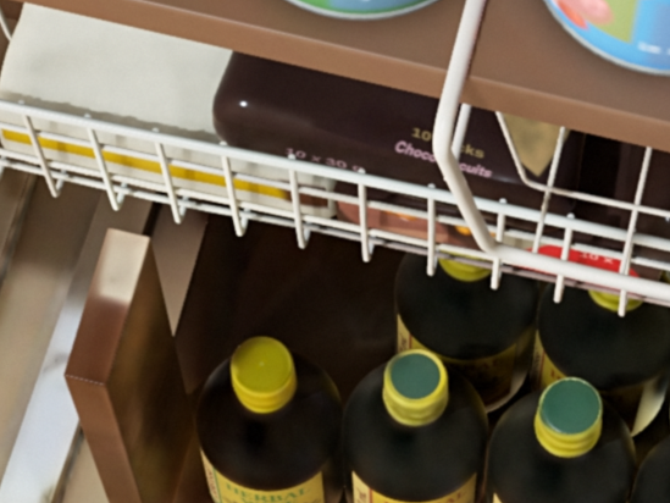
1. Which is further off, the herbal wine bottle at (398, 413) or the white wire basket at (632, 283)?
the herbal wine bottle
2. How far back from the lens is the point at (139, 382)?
1.24 m
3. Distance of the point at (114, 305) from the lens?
1.17 m
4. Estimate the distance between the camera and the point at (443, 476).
1.31 m
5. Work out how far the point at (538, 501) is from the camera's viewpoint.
1.30 m
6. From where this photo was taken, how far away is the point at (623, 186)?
1.10 m
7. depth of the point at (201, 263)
1.47 m
